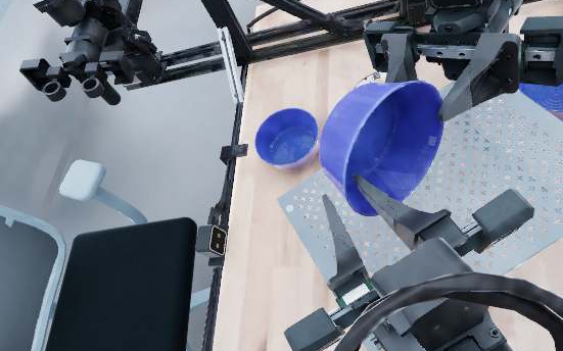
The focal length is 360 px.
From the camera's viewpoint, the closer of point (464, 224) and the blue bowl at pixel (293, 148) is point (464, 224).
Point (490, 329) and the blue bowl at pixel (293, 148) are 49.7 centimeters apart.
Seen from the camera, point (130, 69) lies at a depth of 66.4 centimeters.
The distance between the lens and point (528, 299) is 10.5 centimeters.
The depth gap between point (85, 60) and the farther point (27, 286) is 40.3 centimeters.
Of point (490, 329) and point (109, 203), nearest the camera position is point (490, 329).
The 3D distance between point (528, 299) and point (109, 203) comes to 116.6 centimeters.
